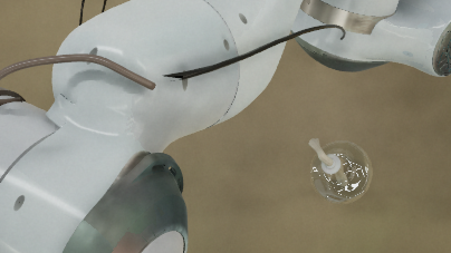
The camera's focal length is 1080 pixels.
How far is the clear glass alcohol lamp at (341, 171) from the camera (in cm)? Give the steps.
Actual size ≈ 7.4 cm
Opposite edges: (341, 140), (341, 203)
Size in the image = 203 - 140 = 63 px
Depth = focal length × actual size / size in the image = 1080 × 7.4 / 63 = 126.9 cm
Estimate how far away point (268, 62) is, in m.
0.832
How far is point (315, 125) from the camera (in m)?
1.363
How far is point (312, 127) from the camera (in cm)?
136.3
